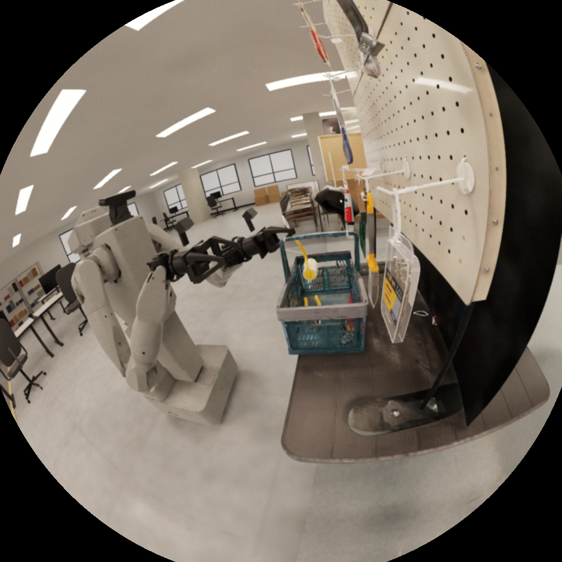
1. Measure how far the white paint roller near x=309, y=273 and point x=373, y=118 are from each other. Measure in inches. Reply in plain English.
~18.0in
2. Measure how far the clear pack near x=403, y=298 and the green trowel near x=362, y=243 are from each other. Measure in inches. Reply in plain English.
~16.1in
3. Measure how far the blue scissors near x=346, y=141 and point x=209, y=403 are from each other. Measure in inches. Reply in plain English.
~48.3in
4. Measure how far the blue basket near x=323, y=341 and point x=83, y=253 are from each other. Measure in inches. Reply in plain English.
~41.9in
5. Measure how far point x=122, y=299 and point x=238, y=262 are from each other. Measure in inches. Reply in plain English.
~23.8in
